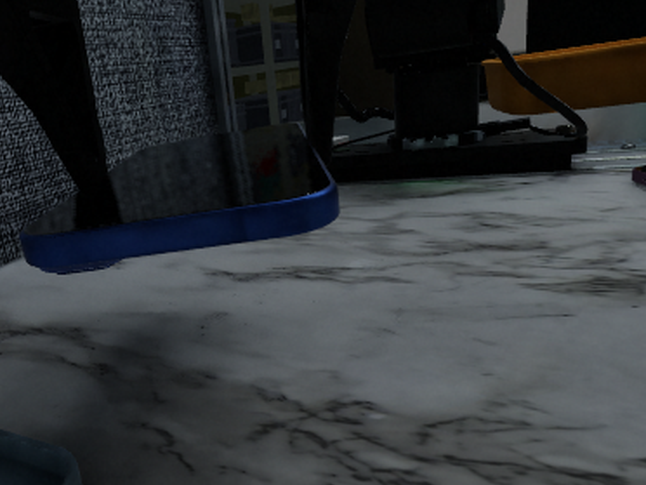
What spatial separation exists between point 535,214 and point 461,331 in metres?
0.156

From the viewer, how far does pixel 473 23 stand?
1.425 ft

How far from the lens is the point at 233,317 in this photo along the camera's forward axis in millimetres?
229

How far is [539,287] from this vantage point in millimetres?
242

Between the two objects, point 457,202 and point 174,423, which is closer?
point 174,423

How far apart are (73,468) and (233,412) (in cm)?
5.2

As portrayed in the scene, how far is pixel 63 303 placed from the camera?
0.840 ft

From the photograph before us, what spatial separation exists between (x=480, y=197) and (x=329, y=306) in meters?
0.191

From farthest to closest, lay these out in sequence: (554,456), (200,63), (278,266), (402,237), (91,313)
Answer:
(200,63), (402,237), (278,266), (91,313), (554,456)

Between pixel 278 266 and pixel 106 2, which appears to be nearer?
pixel 278 266

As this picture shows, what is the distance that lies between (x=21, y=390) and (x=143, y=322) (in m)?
0.062

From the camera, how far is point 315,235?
13.30 inches

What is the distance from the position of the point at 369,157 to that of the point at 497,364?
30.6 cm

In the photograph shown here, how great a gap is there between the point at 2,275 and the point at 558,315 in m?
0.291

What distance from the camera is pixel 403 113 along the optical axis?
0.468 meters

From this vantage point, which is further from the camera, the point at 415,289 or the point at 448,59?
the point at 448,59

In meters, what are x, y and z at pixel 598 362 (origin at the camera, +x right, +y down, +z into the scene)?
(0.078, 0.036, 0.185)

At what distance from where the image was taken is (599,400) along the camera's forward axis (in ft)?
0.545

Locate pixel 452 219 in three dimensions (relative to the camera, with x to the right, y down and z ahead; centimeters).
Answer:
(7.0, -1.2, 34.6)

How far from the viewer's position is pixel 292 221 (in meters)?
0.110

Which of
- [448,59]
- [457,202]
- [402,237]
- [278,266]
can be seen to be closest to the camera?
[278,266]

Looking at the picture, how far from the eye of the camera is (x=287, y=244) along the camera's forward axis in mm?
325

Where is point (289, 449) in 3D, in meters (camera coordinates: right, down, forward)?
(-0.009, 0.055, 0.146)
